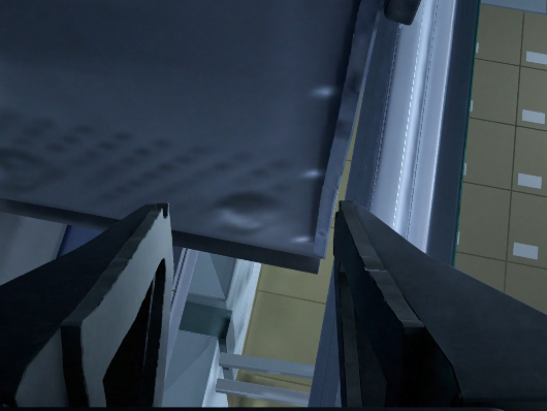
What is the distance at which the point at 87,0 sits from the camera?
0.683ft

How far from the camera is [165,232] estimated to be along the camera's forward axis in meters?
0.145

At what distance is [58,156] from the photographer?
0.971 ft

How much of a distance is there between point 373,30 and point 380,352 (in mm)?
108

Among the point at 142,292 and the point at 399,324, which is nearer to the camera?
the point at 399,324

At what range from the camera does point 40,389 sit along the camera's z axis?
0.083m

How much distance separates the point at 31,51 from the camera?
235 millimetres

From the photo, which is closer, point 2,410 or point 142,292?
point 2,410

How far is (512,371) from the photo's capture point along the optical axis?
0.257 ft

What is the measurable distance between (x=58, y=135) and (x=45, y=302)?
0.640ft

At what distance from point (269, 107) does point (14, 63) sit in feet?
0.268

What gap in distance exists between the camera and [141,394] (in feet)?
0.438

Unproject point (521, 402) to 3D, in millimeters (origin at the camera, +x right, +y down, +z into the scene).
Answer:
(24, 19, 76)

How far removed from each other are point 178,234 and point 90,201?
42 mm

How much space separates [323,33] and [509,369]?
138 millimetres

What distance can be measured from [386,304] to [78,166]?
225 millimetres

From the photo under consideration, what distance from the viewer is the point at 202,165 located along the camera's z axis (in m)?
0.280

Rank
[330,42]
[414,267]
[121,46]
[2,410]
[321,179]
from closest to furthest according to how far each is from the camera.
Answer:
[2,410]
[414,267]
[330,42]
[121,46]
[321,179]

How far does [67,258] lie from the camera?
4.45 inches

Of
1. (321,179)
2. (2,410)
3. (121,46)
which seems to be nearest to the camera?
(2,410)

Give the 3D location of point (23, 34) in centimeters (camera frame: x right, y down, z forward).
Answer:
(-7.4, -5.0, 22.8)

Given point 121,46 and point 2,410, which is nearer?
point 2,410

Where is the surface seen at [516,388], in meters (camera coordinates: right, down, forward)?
(0.024, 0.018, 0.077)
